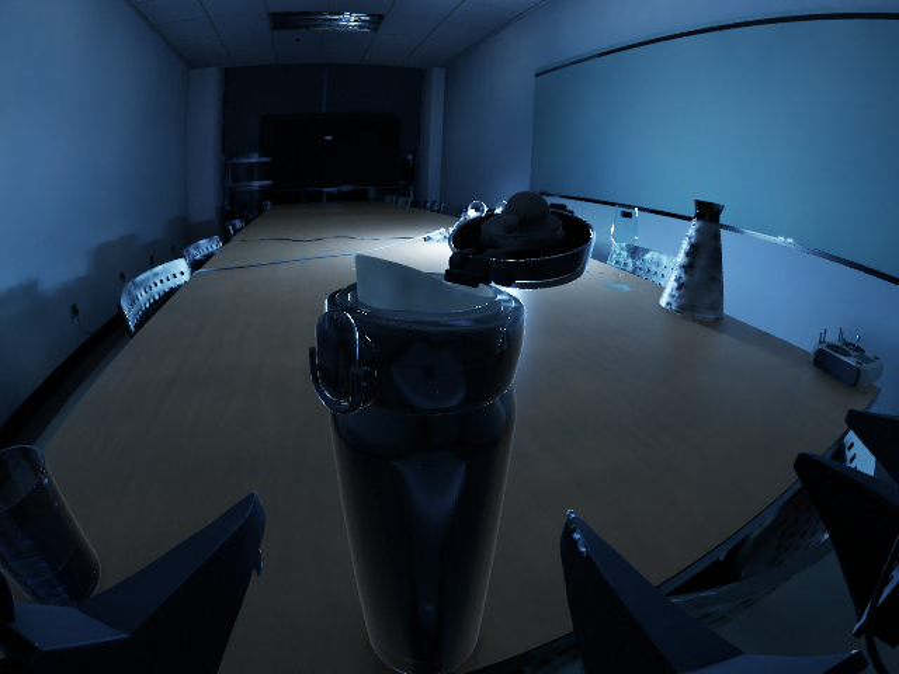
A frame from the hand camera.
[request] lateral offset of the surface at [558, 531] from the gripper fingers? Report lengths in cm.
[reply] Lining my fingers up with the surface at [558, 531] takes a sideways move of 9.6 cm to the right.
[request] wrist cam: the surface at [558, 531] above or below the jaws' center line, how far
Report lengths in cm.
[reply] The gripper's vertical error to the surface at [558, 531], expressed in its own frame, is 15.9 cm down.
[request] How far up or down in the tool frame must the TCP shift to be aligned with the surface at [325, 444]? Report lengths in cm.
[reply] The up/down offset of the surface at [325, 444] from the tool axis, in the tool frame, is 15.0 cm down.
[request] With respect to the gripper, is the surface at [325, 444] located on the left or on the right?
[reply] The surface at [325, 444] lies to the gripper's left.
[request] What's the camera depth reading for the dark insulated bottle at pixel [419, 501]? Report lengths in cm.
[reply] The camera sees the dark insulated bottle at pixel [419, 501] at a depth of 11.7 cm.
